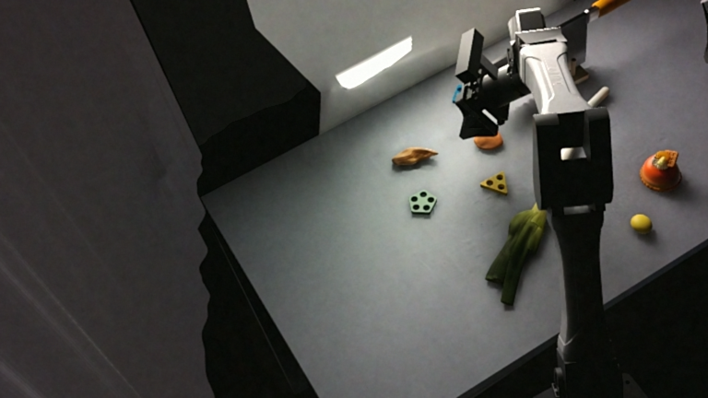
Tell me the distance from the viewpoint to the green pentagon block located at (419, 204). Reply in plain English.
That's 1.37 m.

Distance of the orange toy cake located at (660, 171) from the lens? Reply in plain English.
It's roughly 1.30 m from the lens.

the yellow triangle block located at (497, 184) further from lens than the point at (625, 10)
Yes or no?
No

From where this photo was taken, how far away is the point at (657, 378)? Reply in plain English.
The depth is 1.90 m.

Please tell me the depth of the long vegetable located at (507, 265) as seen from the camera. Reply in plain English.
1.26 m from the camera.

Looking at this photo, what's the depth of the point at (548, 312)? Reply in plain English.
The depth is 1.22 m.

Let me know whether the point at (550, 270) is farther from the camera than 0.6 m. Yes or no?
Yes

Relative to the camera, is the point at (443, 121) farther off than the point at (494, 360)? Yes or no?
Yes

